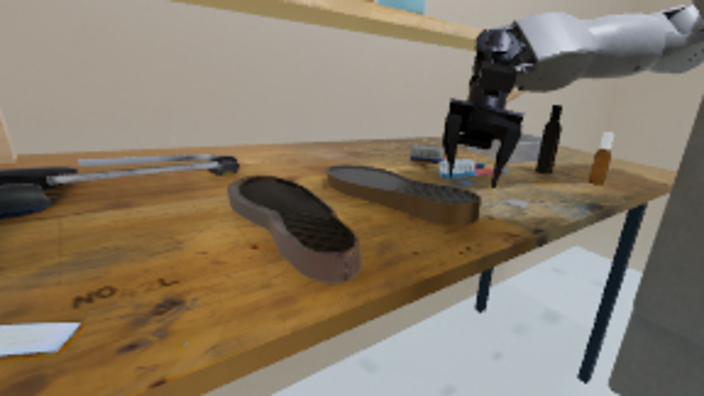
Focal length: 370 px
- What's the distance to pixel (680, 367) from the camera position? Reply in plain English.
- Approximately 0.298 meters.
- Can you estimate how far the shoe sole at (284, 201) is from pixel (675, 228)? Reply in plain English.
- Roughly 0.433 meters.
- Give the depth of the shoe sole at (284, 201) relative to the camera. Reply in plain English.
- Roughly 0.483 meters.
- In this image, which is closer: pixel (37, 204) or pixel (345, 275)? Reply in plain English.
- Pixel (345, 275) is the nearer one.
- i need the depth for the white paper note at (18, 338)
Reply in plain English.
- 0.284 meters from the camera.
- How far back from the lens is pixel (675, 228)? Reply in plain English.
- Roughly 0.283 meters from the viewpoint.
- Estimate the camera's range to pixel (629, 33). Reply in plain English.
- Maybe 0.503 meters.
